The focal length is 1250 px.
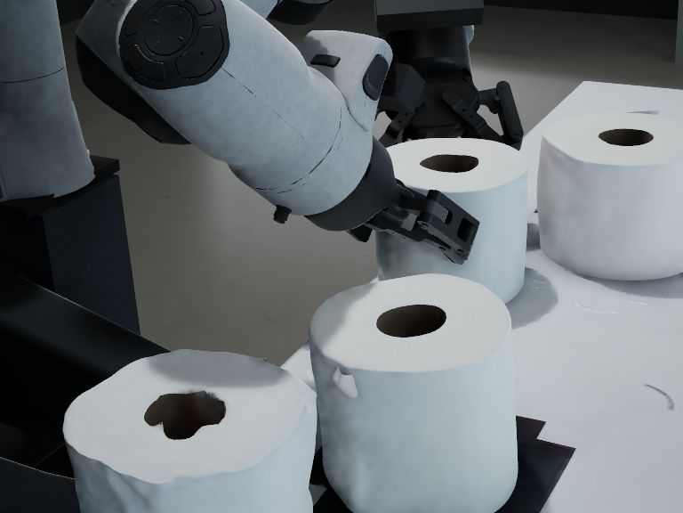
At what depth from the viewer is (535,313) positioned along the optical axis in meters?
0.985

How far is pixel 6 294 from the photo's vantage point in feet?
4.734

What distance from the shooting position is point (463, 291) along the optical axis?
0.798 m

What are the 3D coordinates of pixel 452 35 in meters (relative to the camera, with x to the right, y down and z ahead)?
(0.097, -0.194, 1.098)

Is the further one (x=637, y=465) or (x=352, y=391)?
(x=637, y=465)

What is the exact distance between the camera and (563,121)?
108.2 centimetres

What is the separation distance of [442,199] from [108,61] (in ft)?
0.817

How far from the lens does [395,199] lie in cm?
88.4

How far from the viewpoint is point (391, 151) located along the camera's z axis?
3.399ft

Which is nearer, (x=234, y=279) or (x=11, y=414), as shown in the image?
(x=11, y=414)

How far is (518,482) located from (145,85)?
33.3 centimetres

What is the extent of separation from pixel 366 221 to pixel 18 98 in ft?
2.260

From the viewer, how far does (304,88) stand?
30.07 inches

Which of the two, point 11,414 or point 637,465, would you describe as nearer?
point 637,465

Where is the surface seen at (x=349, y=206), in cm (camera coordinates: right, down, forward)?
(0.5, -3.4, 85.4)

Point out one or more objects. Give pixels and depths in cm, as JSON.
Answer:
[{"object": "white toilet paper roll", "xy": [423, 446], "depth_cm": 72.8}]

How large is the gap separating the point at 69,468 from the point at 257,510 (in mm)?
1010

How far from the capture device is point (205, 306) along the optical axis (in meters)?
2.668
